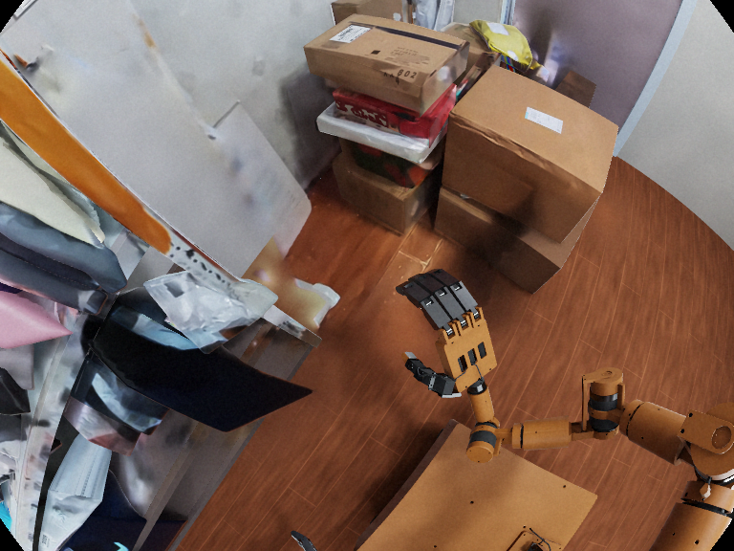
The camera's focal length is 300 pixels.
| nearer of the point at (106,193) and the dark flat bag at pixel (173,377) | The point at (106,193) |
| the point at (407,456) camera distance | 40.8 inches |
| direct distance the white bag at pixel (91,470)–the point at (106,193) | 32.8 inches |
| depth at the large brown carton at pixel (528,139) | 29.5 inches |
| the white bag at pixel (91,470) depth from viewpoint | 18.8 inches |
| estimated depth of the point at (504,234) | 41.4 inches |
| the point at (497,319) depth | 47.1 inches |
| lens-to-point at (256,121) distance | 40.4 inches |
